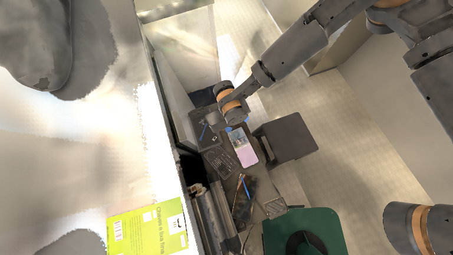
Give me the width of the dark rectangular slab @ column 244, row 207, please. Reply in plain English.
The dark rectangular slab @ column 244, row 207 is approximately 76 mm in width.
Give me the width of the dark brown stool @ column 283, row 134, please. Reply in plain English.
The dark brown stool @ column 283, row 134 is approximately 383 mm in width.
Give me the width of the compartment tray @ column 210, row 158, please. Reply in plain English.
The compartment tray @ column 210, row 158 is approximately 84 mm in width.
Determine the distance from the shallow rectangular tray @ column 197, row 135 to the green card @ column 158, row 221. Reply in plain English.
distance from the shallow rectangular tray @ column 197, row 135 to the green card @ column 158, row 221 is roughly 363 mm
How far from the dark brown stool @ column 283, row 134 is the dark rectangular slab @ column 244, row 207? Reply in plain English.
The distance from the dark rectangular slab @ column 244, row 207 to the dark brown stool @ column 283, row 134 is 545 mm.
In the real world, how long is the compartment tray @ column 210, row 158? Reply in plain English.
From one end to the other, the compartment tray @ column 210, row 158 is roughly 137 mm.
